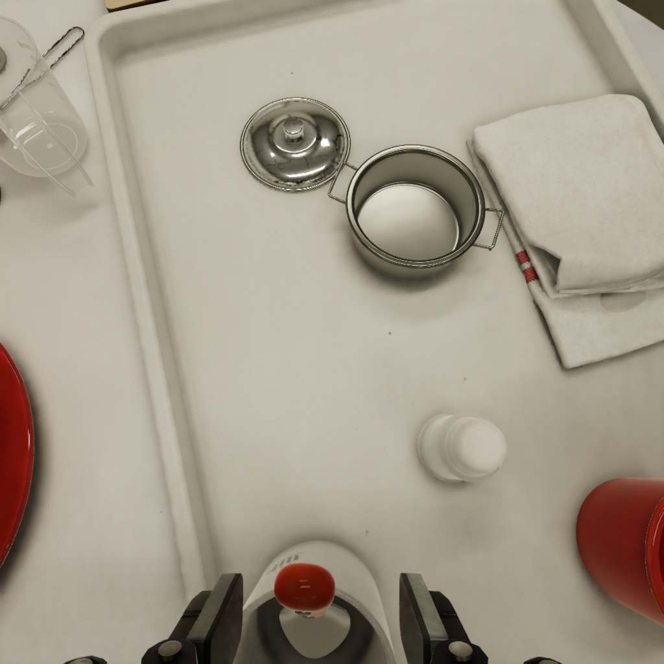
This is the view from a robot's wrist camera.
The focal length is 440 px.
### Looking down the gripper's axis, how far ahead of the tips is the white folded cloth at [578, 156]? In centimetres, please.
18.6 cm.

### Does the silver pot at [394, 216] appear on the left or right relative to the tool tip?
Right.

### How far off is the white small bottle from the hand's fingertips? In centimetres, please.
12.9 cm.

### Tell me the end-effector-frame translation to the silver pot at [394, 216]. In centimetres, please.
Right: 5.4 cm, up: 19.5 cm, forward: 19.0 cm.

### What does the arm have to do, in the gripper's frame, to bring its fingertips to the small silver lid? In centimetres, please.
Left: 3.3 cm, up: 25.8 cm, forward: 19.3 cm.

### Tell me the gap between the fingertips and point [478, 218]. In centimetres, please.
25.7 cm.

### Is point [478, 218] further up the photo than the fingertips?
Yes.

